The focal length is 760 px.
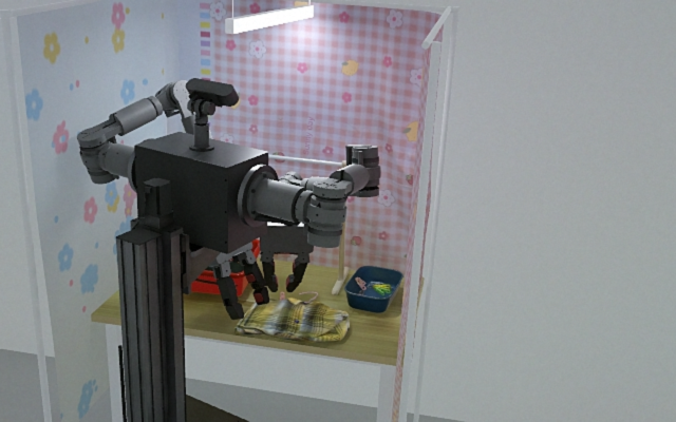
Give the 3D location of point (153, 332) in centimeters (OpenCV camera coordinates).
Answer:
(-48.4, 32.0, 199.7)

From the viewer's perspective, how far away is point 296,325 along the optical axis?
243.8 cm

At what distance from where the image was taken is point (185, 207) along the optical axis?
2031mm

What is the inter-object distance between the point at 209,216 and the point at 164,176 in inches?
6.81

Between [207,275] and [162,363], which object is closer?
[162,363]

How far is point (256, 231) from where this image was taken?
209.6cm

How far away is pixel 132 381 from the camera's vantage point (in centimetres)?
204.4

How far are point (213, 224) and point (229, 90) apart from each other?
35.5 cm

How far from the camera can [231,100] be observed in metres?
2.01

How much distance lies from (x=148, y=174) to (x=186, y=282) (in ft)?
1.03

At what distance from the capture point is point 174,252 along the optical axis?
195.2 cm

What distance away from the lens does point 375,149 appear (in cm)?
214.9

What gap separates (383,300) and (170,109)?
93.8 centimetres

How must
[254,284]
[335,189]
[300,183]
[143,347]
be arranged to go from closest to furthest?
[335,189] < [143,347] < [300,183] < [254,284]

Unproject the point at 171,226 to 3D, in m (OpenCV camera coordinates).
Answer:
(-0.429, 0.039, 1.962)

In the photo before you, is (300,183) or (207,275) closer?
(300,183)

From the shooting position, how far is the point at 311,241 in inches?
75.01
